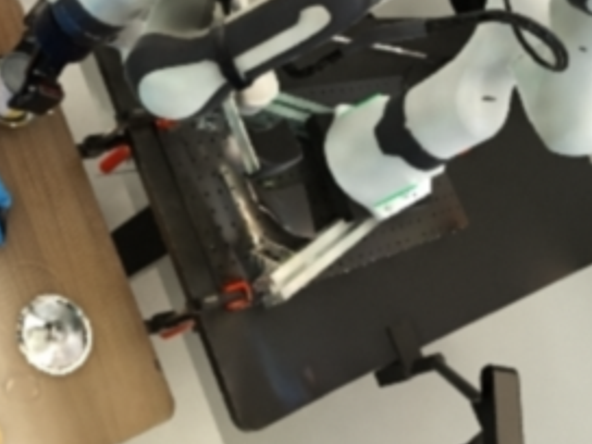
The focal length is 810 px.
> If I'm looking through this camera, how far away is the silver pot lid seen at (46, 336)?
~94.8 cm
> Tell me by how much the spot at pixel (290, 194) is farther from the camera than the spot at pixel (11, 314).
~23.6 cm
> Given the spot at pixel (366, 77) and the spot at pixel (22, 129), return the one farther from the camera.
the spot at pixel (366, 77)
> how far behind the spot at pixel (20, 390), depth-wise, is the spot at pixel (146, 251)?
~28.6 cm
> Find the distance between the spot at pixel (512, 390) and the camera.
~90.1 cm
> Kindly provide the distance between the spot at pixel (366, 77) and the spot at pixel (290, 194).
~39.8 cm
